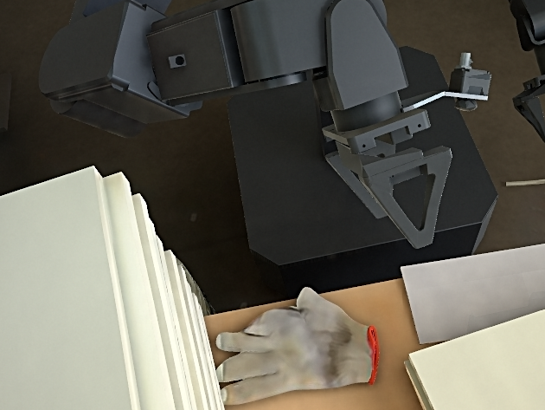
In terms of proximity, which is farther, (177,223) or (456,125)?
(177,223)

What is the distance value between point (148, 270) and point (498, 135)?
1.51m

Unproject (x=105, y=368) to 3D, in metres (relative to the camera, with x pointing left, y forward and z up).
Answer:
(0.104, 0.348, -0.102)

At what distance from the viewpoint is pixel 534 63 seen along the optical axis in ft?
6.00

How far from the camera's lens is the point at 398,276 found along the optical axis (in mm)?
1515

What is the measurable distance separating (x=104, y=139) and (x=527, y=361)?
1.65 m

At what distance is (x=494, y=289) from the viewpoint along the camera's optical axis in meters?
0.64

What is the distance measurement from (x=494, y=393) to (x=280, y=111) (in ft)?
3.71

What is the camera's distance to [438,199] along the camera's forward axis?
1.410ft

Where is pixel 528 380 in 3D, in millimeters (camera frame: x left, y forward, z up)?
(-247, 545, -169)

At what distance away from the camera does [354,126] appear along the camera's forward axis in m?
0.45

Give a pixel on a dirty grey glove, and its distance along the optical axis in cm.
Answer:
[315,361], 61.6 cm

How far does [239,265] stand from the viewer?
5.252 feet

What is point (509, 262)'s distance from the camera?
65.4 cm

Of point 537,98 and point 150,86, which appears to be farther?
point 537,98

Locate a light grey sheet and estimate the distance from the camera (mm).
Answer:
[459,287], 648 mm

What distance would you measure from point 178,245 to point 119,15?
120.3 cm

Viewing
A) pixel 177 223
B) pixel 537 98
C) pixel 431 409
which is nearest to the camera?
pixel 431 409

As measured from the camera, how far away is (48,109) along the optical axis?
6.710 feet
